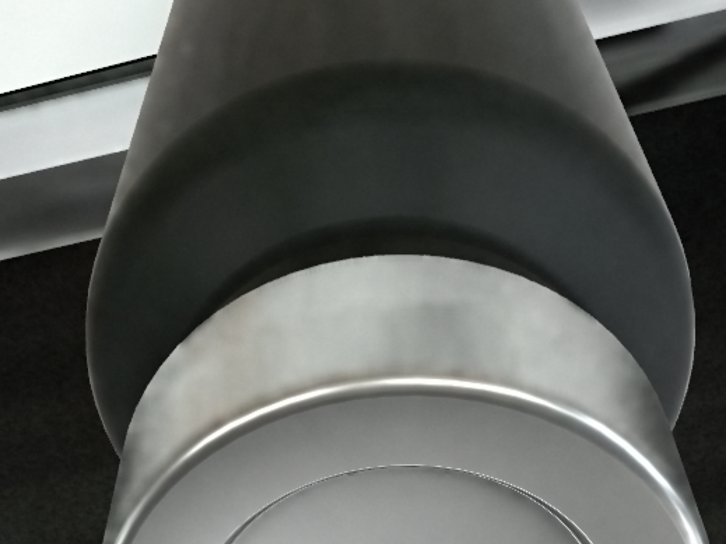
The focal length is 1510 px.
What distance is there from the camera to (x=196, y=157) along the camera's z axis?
0.162 meters

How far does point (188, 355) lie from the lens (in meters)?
0.140

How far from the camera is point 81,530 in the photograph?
1396 millimetres

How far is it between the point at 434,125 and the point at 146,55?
0.803 ft

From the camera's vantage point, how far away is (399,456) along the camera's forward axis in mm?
125

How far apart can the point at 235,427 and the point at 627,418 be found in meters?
0.033

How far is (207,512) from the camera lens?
0.128 meters

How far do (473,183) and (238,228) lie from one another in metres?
0.025

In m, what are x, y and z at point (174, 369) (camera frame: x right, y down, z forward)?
(-0.018, 0.009, 0.140)

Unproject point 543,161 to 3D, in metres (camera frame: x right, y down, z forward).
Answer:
(0.019, -0.012, 0.159)

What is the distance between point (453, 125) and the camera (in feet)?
0.518

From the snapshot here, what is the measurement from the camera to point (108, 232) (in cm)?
17.1

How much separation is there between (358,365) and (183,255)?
0.140ft

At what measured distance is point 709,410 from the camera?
134.2cm

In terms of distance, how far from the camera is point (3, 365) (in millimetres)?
1310

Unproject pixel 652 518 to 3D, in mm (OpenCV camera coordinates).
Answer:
(25, 21, 129)

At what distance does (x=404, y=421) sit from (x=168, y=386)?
0.026 m
